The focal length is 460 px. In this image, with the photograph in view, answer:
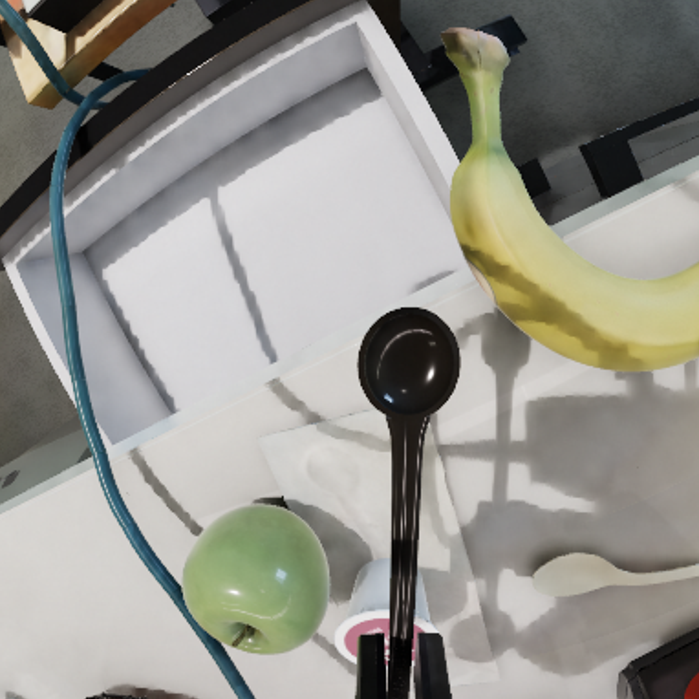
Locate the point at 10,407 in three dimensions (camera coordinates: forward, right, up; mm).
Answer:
(1294, -1179, -210)

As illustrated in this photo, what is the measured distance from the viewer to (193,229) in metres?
0.359

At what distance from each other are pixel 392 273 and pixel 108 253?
0.254 metres

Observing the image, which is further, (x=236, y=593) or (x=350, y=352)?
(x=350, y=352)

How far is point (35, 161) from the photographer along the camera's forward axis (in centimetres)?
104.3

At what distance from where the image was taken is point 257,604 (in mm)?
164

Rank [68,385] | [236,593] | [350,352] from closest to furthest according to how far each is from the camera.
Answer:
[236,593] → [350,352] → [68,385]

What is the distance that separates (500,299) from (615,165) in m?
0.189

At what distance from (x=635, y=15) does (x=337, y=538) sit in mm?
1291

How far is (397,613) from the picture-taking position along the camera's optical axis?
0.104m

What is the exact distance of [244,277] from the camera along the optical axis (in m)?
0.366

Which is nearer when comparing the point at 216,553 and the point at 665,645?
the point at 216,553

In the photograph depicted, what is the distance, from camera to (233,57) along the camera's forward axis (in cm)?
22.2

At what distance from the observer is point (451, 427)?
0.203 meters

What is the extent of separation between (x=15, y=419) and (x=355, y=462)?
1614 millimetres

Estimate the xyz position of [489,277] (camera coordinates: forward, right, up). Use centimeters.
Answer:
(15.9, 5.0, 2.6)

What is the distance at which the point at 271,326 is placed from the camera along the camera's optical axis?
37.5 centimetres
